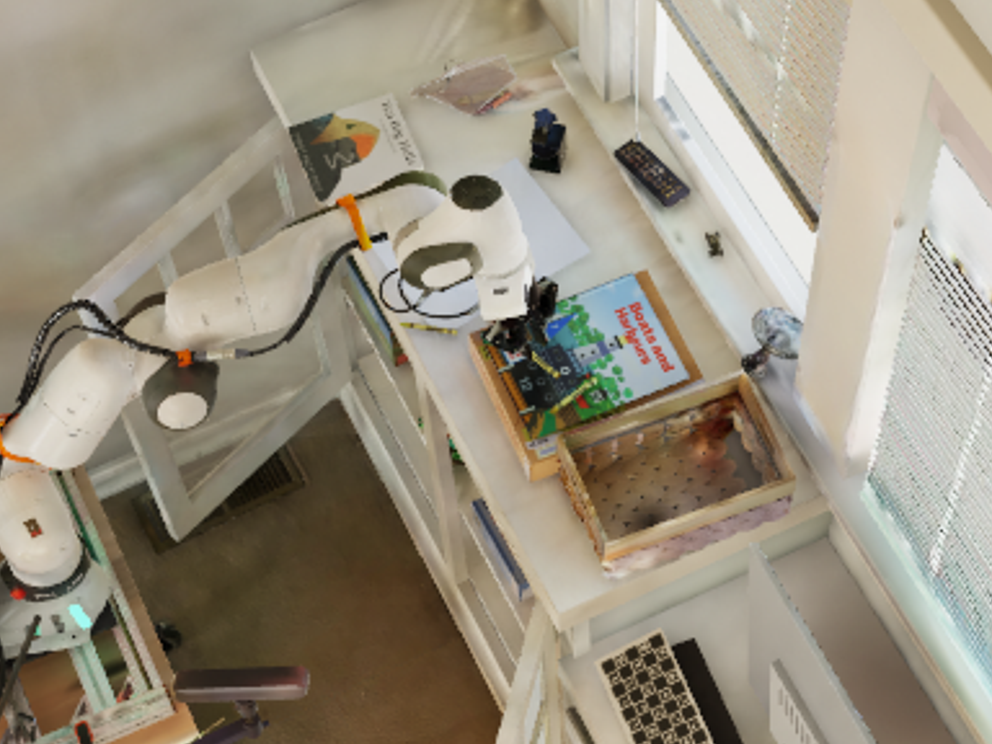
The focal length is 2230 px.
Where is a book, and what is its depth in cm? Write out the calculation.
Position in the image: (605, 313)
Opposite edges: (506, 386), (661, 324)
Size in pixels = √((661 − 506)² + (386 − 324)²) = 167 px
True size ≈ 25.3 cm
Distance from the camera = focal length × true size ÷ size in pixels = 2230 × 25.3 ÷ 167 = 337.8 cm
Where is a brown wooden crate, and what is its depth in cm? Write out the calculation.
Position in the image: (727, 479)
Opposite edges: (576, 511), (777, 437)
Size in pixels = √((777 − 576)² + (511 − 437)²) = 214 px
True size ≈ 30.7 cm
Distance from the camera = focal length × true size ÷ size in pixels = 2230 × 30.7 ÷ 214 = 319.9 cm
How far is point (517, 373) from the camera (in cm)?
331.7
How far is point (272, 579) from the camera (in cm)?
446.0
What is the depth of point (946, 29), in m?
2.30
